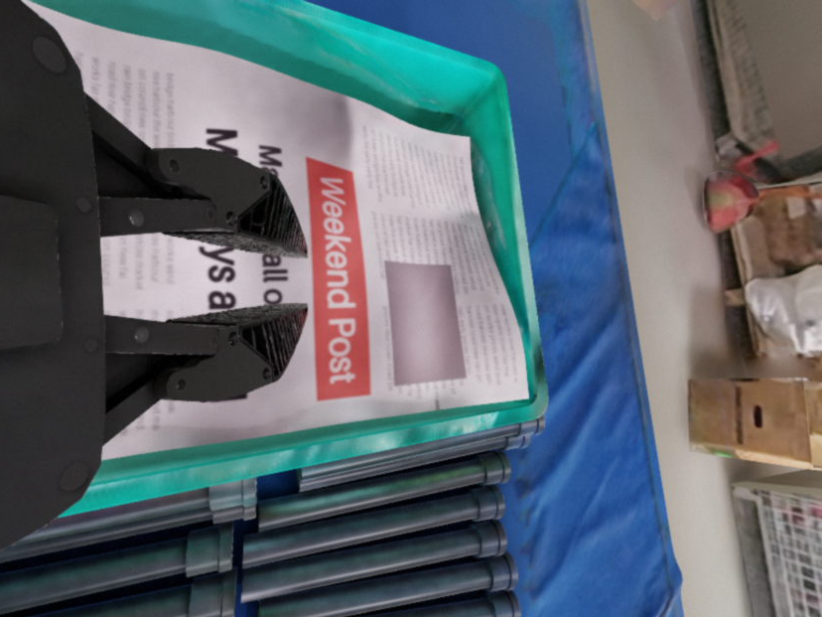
Work out how much the end effector should move sideways and vertically to point at the spot at (454, 477).
[1] left by 2.5 inches and up by 7.8 inches
[2] right by 2.5 inches and up by 7.8 inches
[3] right by 2.5 inches and down by 7.8 inches
[4] left by 2.5 inches and down by 7.8 inches
Answer: 3
Suppose you drive the end effector forward by 0.9 inches. Would you still come up short of the tube at pixel (8, 584)?
[1] No
[2] Yes
Answer: 1
Does the spot at (343, 270) lie closer than 1 inch to the tips of the claw?
[1] Yes
[2] No
Answer: 2
The spot at (427, 577) closer than 30 inches to the fingertips?
[1] Yes
[2] No
Answer: 1
how far till the fingertips are even with the spot at (454, 477)
[1] 7.5 inches
[2] 15.2 inches
Answer: 1
how far is the tube at pixel (8, 584) off the gripper centerline, left or right?
[1] left by 8.2 inches
[2] right by 8.2 inches
Answer: 1
